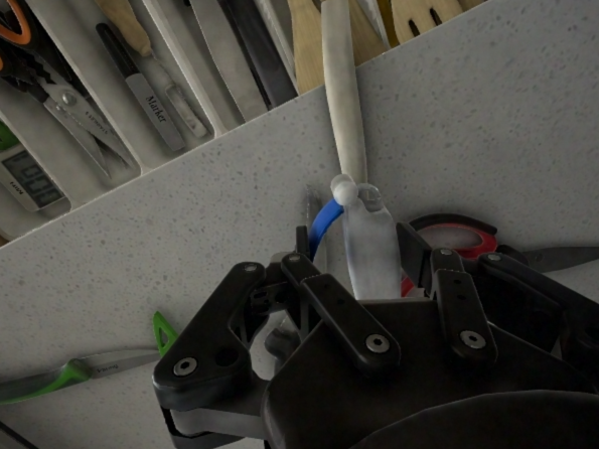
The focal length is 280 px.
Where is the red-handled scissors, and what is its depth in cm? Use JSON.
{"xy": [540, 261], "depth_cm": 23.9}
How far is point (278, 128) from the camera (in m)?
0.19
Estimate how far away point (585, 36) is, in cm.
18.4
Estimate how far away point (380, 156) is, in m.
0.20
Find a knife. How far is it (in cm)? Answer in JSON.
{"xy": [63, 377], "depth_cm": 24.5}
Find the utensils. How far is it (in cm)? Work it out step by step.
Location: (226, 40)
Opposite edges: (201, 30), (255, 2)
Span in the image = sqrt((255 - 201)^2 + (30 - 2)^2) = 61 px
Real span: about 6.0 cm
Distance = focal length * real span / span in the image = 280 * 6.0 / 61 = 27.5 cm
